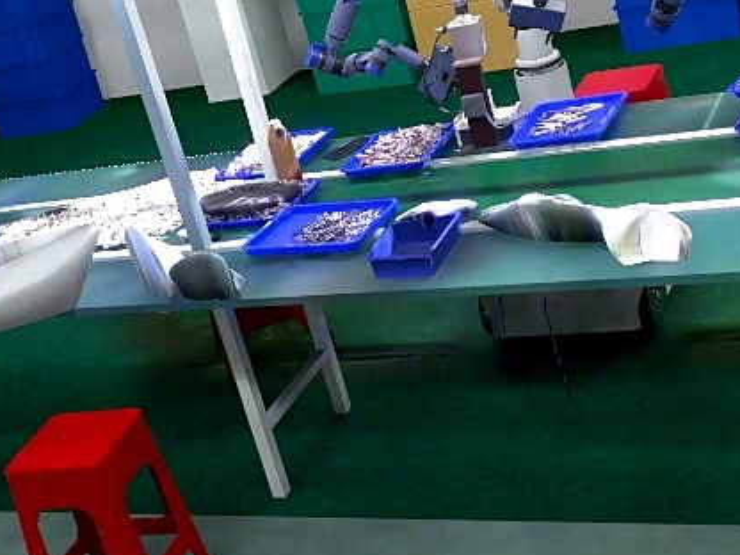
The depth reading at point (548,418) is 14.1 feet.
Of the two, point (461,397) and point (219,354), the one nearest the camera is point (461,397).
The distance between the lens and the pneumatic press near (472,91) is 13.4 feet.
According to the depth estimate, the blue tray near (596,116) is 13.6 feet from the camera.
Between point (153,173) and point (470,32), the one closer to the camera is point (470,32).
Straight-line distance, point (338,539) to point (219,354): 4.7 feet.
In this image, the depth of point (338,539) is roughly 13.1 feet.
